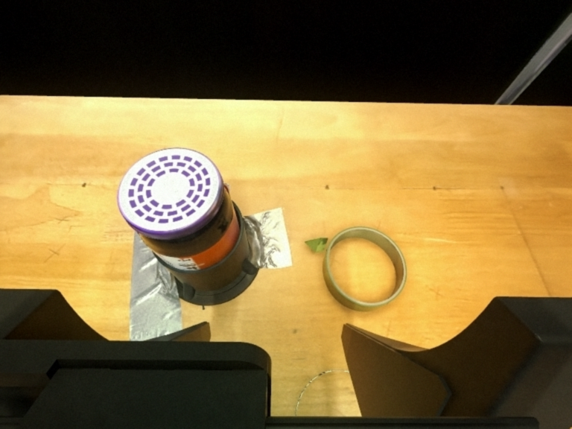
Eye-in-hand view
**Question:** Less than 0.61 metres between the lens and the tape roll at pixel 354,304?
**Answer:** Yep.

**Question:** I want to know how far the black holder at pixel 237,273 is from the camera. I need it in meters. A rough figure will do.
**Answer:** 0.28 metres.

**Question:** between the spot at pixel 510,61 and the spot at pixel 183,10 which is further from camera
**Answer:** The spot at pixel 510,61.

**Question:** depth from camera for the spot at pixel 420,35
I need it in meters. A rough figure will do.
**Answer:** 0.60 metres.

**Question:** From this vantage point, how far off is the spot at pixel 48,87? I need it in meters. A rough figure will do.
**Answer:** 0.70 metres.

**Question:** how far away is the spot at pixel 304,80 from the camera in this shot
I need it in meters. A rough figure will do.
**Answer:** 0.71 metres.

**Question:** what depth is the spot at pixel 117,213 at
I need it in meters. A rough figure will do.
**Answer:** 0.32 metres.

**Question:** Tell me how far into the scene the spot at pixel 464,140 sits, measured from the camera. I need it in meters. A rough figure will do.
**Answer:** 0.39 metres.

